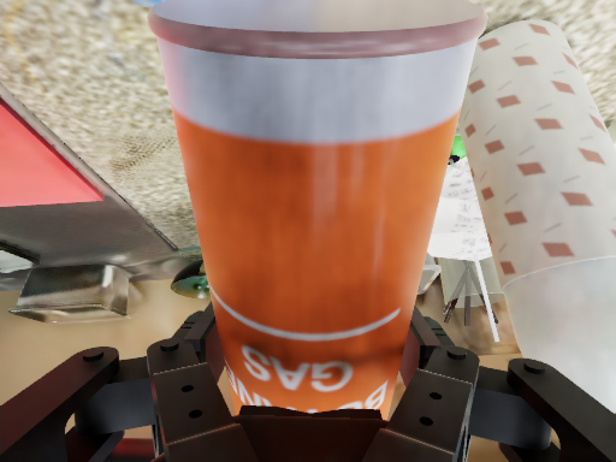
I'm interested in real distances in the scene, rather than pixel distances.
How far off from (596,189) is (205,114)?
0.211 metres

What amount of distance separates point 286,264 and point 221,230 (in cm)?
1.6

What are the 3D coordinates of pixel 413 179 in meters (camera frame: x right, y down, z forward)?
(0.020, -0.010, 0.073)

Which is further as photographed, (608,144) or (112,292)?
(112,292)

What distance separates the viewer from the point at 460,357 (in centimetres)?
10.5

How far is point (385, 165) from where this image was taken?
68mm

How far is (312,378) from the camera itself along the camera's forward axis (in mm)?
102

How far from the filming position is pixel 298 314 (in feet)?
0.287

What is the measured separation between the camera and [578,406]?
86 millimetres

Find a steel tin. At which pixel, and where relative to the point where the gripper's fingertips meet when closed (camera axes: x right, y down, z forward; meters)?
[43, 286], offset (-0.417, 0.051, 0.459)

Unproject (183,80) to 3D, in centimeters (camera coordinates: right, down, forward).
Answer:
(-2.1, -2.6, 6.6)

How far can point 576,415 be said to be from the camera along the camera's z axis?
0.272 ft

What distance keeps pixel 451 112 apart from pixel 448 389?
5.7 centimetres

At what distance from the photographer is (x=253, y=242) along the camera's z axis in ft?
0.256

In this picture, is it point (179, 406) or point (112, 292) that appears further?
point (112, 292)

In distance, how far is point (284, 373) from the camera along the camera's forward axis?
10.2 cm

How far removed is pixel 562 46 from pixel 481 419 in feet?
0.806

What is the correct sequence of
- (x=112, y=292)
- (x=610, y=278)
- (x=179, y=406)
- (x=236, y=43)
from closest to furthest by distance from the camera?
(x=236, y=43)
(x=179, y=406)
(x=610, y=278)
(x=112, y=292)
